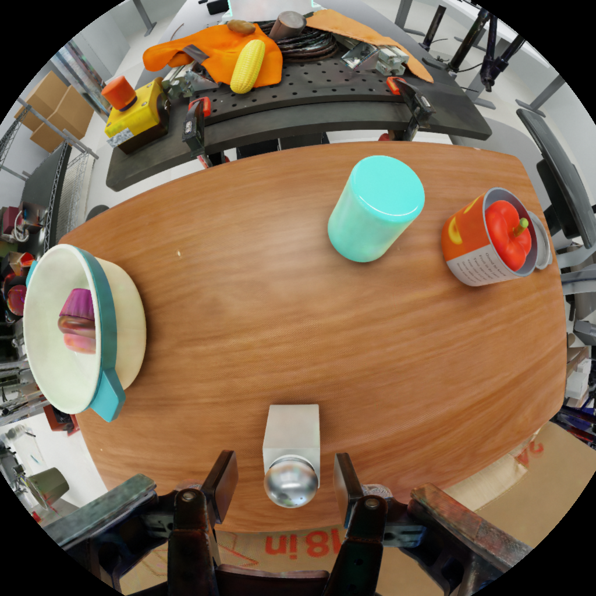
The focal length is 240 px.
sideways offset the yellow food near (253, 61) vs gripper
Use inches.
left: 1.8 in
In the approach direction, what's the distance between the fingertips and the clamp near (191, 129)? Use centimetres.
5.5 cm
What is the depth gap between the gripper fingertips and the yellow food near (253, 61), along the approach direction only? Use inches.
1.9 in
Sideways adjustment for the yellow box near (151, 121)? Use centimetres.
left: 17.7 cm
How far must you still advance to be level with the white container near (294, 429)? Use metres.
0.014 m
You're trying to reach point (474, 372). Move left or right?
right
